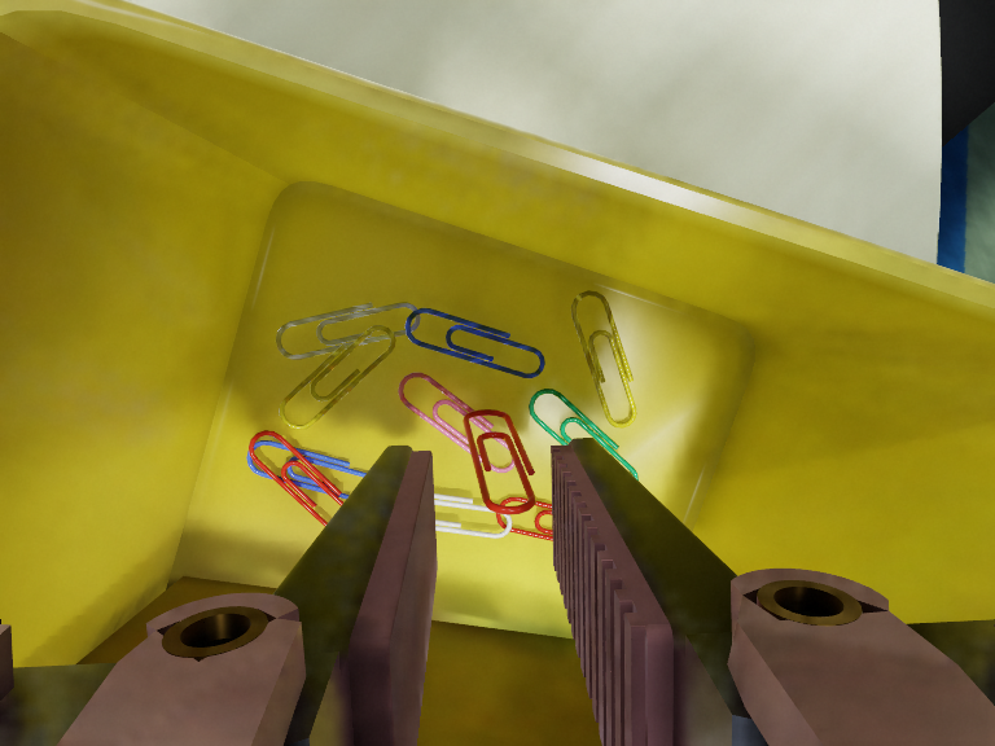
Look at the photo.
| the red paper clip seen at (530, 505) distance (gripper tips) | 1.3 centimetres |
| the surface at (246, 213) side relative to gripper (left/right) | Left |
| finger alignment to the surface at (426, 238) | 1.3 centimetres to the left / 4.3 centimetres up |
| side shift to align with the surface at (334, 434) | 3.6 centimetres to the left |
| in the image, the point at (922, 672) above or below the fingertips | Below |
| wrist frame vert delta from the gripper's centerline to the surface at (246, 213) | 4.8 centimetres up |
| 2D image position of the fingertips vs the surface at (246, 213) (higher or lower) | Lower |
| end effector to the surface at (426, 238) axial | 6.1 centimetres |
